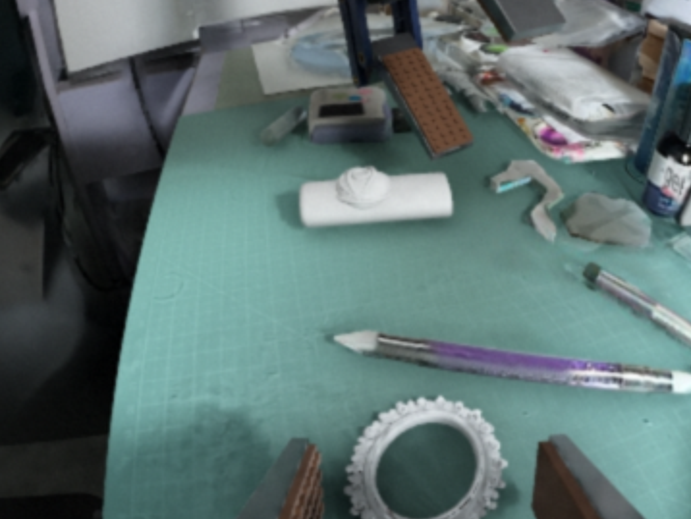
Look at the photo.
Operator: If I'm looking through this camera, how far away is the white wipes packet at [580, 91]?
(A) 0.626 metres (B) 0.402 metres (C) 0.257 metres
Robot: (C) 0.257 metres
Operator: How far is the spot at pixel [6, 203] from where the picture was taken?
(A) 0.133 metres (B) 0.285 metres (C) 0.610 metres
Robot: (C) 0.610 metres
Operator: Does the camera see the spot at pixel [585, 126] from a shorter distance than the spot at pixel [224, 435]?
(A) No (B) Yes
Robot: (A) No
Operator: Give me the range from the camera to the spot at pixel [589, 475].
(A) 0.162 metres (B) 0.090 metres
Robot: (B) 0.090 metres
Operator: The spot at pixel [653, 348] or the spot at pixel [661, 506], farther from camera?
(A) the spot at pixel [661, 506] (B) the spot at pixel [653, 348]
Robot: (B) the spot at pixel [653, 348]
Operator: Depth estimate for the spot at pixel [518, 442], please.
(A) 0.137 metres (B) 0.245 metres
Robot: (A) 0.137 metres
